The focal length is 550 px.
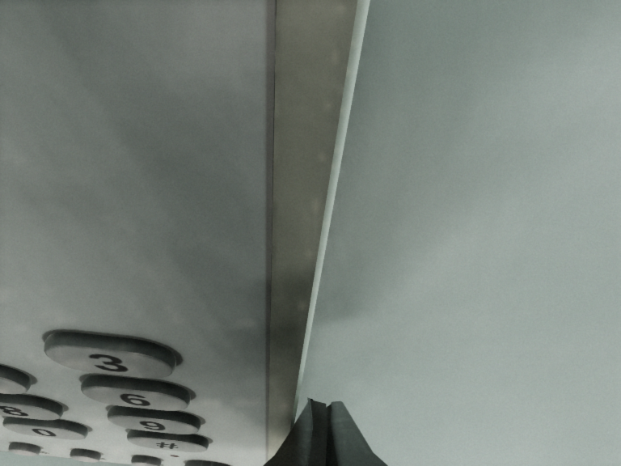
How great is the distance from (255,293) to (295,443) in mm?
55

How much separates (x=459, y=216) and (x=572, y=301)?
4.2cm

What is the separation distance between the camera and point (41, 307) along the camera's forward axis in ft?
0.233

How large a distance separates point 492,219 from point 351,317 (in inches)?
1.84

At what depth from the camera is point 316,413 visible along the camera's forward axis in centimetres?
12.3

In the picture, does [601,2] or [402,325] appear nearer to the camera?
[601,2]

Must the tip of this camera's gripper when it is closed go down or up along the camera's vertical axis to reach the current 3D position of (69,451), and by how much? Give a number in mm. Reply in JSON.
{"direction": "down", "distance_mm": 23}

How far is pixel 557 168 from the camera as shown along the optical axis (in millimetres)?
111

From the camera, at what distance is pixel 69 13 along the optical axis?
0.033m

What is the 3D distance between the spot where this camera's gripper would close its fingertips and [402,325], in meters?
0.029

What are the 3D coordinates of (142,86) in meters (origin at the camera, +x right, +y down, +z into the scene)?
(-0.011, -0.010, 0.037)

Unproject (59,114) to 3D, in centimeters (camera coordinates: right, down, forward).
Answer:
(-1.8, -0.9, 4.0)

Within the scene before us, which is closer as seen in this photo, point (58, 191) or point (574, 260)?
point (58, 191)

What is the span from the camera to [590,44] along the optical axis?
93 millimetres

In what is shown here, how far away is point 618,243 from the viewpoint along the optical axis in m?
0.123

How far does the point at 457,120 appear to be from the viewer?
10.5cm

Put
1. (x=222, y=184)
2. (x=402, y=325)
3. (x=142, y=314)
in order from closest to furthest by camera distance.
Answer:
(x=222, y=184) → (x=142, y=314) → (x=402, y=325)

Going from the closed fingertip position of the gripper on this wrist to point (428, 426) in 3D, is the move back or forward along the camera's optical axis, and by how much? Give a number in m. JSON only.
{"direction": "forward", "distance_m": 0.046}

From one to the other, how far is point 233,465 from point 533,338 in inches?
3.58

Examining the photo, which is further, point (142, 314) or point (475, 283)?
point (475, 283)

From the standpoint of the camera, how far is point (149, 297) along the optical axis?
65mm

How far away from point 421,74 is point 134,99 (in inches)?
2.82

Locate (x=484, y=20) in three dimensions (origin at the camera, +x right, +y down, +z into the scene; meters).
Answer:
(0.029, -0.036, 0.092)

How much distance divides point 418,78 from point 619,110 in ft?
0.125

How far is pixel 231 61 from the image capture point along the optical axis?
0.035 meters

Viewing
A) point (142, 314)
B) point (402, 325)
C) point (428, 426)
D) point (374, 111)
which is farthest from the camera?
point (428, 426)

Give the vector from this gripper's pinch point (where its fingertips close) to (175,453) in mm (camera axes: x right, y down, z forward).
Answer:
(-40, 19, 12)
